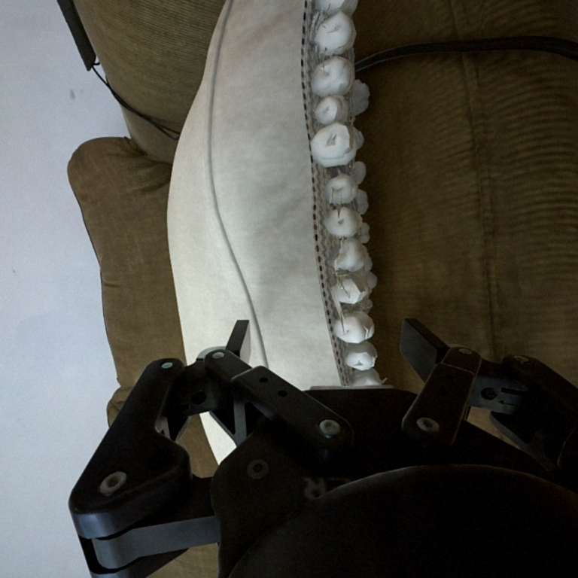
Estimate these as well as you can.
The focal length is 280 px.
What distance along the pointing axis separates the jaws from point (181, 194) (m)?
The forward offset of point (181, 194) from the gripper's fingertips along the gripper's axis is 0.08 m.

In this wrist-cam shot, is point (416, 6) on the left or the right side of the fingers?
To reach point (416, 6), the hand has to go right.

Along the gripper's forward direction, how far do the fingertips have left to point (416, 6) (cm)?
The forward distance from the fingertips along the gripper's axis to point (416, 6) is 2 cm.

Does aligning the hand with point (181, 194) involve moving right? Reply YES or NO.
NO

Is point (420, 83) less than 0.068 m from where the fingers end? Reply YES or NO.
NO

